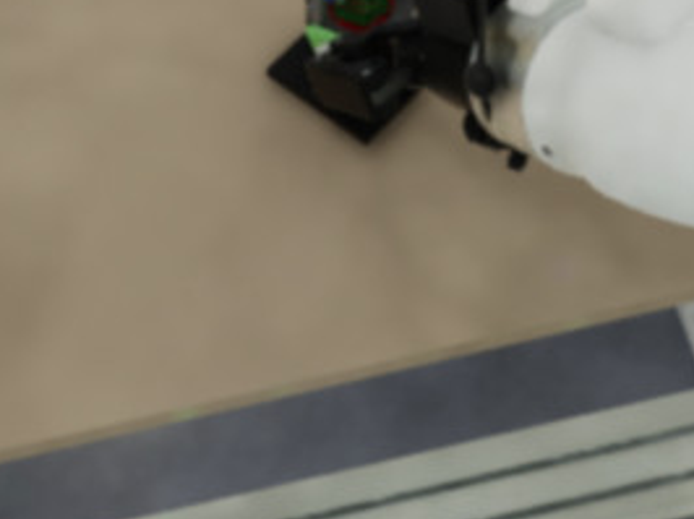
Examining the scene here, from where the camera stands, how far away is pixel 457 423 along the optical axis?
193.2 centimetres

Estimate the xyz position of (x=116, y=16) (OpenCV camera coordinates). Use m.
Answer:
(-0.153, -0.161, 1.120)

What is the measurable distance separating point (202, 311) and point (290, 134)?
0.136 metres

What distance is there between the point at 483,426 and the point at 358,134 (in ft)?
2.999

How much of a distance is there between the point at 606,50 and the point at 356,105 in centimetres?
19.0

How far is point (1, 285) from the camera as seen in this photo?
102.5cm

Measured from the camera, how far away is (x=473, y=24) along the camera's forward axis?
2.801 ft

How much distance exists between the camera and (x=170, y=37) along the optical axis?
1.112 m

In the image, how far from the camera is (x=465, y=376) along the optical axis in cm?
195.9

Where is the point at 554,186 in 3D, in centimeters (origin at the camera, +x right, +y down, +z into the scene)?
(12.8, -4.5, 106.1)

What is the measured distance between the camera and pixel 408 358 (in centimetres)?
100.8

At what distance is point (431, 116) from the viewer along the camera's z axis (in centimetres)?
108.5

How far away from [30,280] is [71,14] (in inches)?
7.84

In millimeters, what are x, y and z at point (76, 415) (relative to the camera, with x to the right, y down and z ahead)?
(-157, 91, 985)

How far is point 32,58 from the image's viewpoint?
110.4cm

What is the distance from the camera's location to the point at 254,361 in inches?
39.49
